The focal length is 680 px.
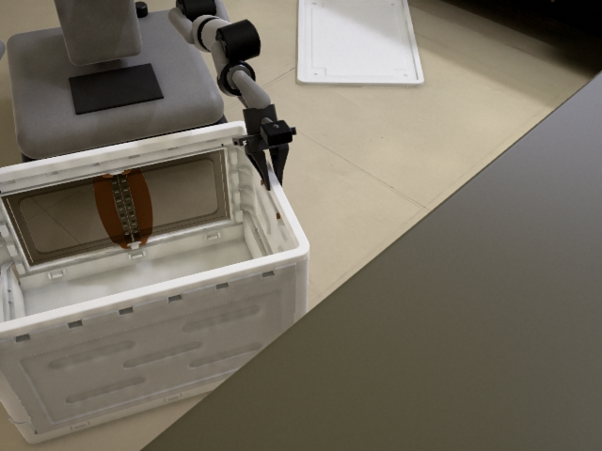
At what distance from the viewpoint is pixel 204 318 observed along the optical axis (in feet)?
3.62

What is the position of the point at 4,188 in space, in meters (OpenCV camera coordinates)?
(-0.533, -0.067, 1.219)

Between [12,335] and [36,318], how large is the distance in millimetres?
41

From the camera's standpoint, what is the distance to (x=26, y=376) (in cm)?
104.5

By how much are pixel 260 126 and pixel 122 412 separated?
561 mm

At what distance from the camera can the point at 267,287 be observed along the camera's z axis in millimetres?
1095

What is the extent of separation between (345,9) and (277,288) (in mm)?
1431

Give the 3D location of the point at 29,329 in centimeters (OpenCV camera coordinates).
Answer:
(-38.9, 14.9, 97.3)

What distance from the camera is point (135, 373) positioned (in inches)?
44.96

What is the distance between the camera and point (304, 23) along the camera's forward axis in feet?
7.23

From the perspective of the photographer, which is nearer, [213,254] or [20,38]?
[213,254]

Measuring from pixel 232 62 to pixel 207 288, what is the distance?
1.234 ft

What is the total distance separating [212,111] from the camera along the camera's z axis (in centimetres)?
158.8

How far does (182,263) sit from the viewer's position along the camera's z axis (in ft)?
4.82

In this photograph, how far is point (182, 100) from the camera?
1.57 meters

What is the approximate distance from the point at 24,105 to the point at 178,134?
1.603 ft

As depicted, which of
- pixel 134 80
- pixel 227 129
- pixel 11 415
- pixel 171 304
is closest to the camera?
pixel 171 304

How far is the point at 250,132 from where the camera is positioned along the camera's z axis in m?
1.16

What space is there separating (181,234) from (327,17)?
1.11m

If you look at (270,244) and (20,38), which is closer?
(270,244)

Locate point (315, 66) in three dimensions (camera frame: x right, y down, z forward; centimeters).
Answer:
(4.3, -47.5, 202.2)

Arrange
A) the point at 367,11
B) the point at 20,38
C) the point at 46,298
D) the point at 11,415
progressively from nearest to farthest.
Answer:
the point at 11,415 → the point at 46,298 → the point at 20,38 → the point at 367,11

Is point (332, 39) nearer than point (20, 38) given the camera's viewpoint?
No
